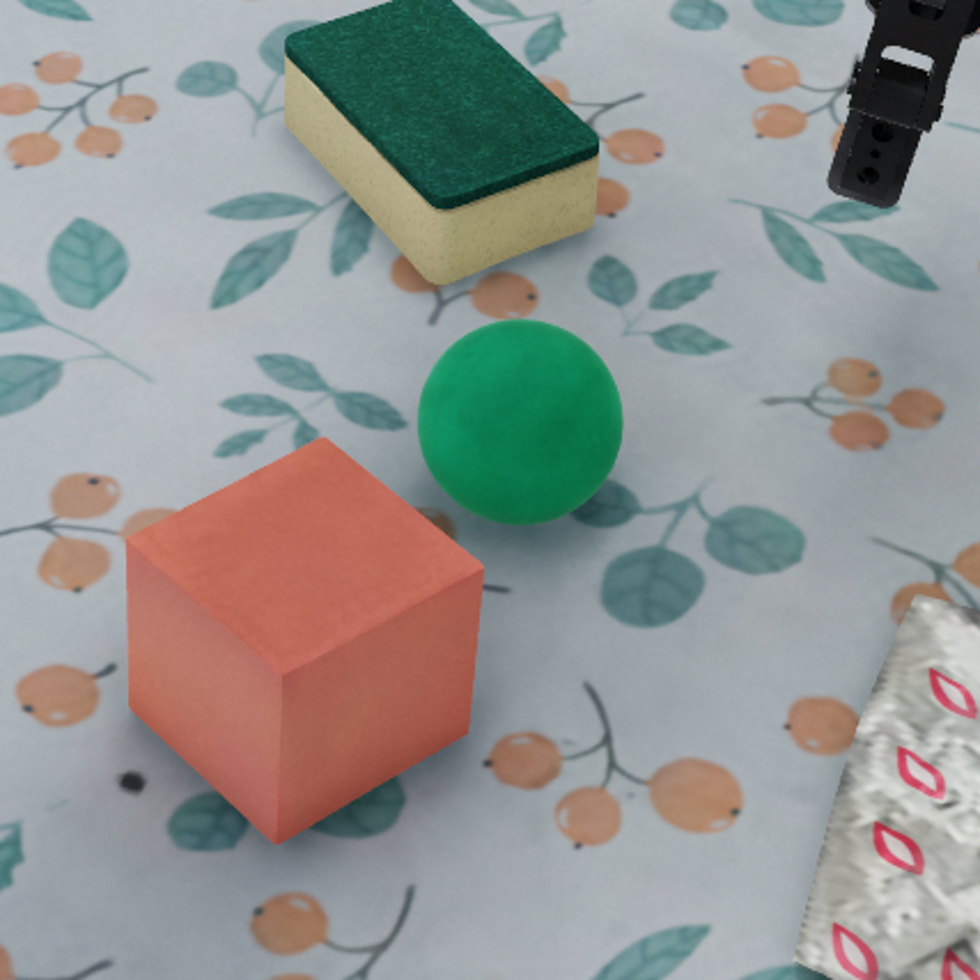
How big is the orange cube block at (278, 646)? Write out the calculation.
Physical size ≈ 10.6 cm
Edge pixels: (146, 724), (456, 542)
Size in the image = √((456 − 146)² + (724 − 542)²) = 359 px
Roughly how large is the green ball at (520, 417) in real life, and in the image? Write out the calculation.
Physical size ≈ 6.2 cm
Edge pixels: (520, 319), (520, 525)
Size in the image = 525 − 319 = 206 px
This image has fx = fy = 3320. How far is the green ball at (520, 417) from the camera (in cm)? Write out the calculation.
Distance = focal length × physical size ÷ size in the image = 3320 × 6.2 ÷ 206 = 99.9 cm
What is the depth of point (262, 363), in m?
1.070
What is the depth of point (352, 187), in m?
1.133
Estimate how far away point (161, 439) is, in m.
1.041
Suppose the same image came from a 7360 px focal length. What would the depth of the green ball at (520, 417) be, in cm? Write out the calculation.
Distance = focal length × physical size ÷ size in the image = 7360 × 6.2 ÷ 206 = 221.5 cm
